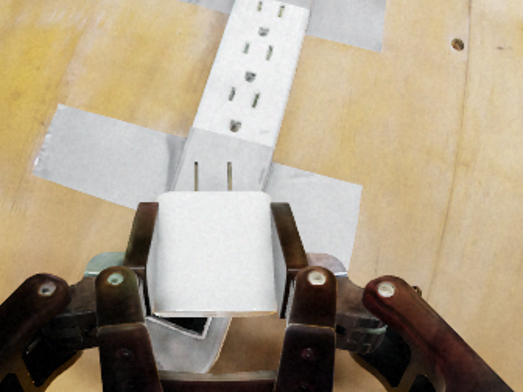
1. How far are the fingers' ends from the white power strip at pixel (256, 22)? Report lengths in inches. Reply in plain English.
About 4.9 inches straight-line.
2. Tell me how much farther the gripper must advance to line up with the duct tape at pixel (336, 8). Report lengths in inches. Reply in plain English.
Estimated 5.8 inches.
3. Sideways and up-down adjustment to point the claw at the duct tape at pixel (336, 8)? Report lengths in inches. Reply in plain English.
3.2 inches right and 2.3 inches up to line up with the duct tape at pixel (336, 8).
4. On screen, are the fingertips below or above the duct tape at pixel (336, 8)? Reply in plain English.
The fingertips appear below the duct tape at pixel (336, 8) in the image.
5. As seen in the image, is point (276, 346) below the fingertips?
Yes.
